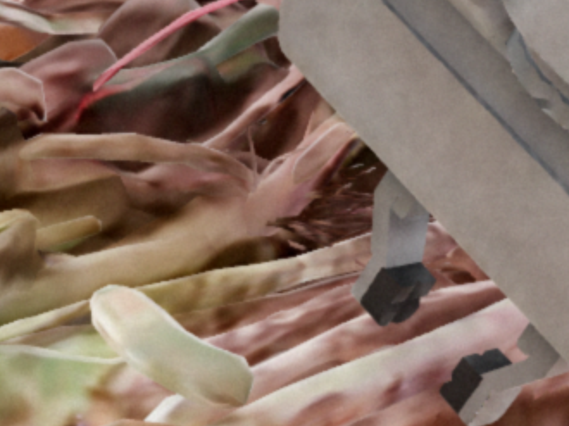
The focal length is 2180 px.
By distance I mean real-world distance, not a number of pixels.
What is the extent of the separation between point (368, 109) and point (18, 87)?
0.138 metres

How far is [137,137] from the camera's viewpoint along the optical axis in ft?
2.400

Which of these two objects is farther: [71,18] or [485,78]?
[71,18]

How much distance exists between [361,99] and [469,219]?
0.171ft

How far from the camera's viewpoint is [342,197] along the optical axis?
751 mm

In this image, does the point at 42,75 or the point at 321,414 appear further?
the point at 42,75

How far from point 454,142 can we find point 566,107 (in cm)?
5.1

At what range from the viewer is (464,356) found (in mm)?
673

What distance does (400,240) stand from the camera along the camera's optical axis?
2.178ft

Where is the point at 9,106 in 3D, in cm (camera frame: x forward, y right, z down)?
(73.0, -9.2, -3.6)

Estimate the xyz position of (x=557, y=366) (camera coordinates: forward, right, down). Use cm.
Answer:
(62.5, 7.9, 4.4)

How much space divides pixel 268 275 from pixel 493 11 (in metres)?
0.151

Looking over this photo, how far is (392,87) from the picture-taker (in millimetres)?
641

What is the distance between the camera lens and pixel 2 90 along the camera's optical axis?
0.723 m

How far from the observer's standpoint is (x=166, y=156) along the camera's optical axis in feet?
2.411

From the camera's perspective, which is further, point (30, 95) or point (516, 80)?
point (30, 95)

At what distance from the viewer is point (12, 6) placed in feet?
2.479

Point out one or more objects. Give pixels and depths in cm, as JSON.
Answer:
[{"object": "green onion", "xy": [254, 285], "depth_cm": 71.7}]
